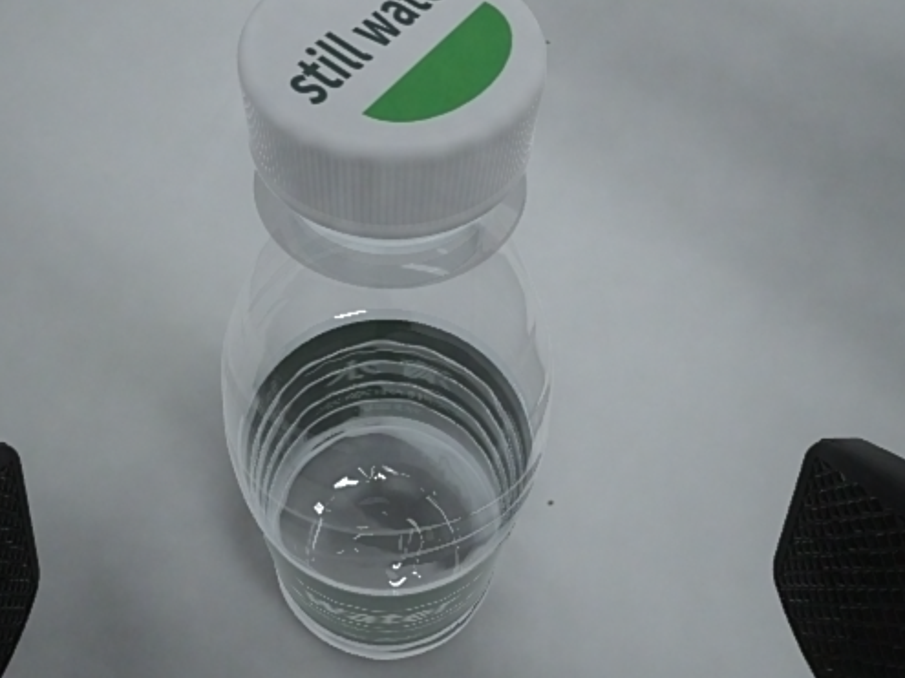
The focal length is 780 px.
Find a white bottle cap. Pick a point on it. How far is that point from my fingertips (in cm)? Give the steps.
Where the fingertips would meet: at (407, 520), depth ≈ 9.0 cm
White bottle cap: at (412, 121), depth ≈ 7.0 cm
Ahead = object depth - fingertip depth = 7.0 - 9.0 = -2.0 cm
Right of the fingertips ≈ 0.0 cm
Down from the fingertips ≈ -4.2 cm
Straight-line distance = sqrt(ahead^2 + right^2 + down^2) = sqrt((-2.0)^2 + 0.0^2 + (-4.2)^2) = 4.7 cm
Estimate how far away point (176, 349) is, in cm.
26.3
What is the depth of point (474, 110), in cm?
7.0
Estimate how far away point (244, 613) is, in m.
0.22
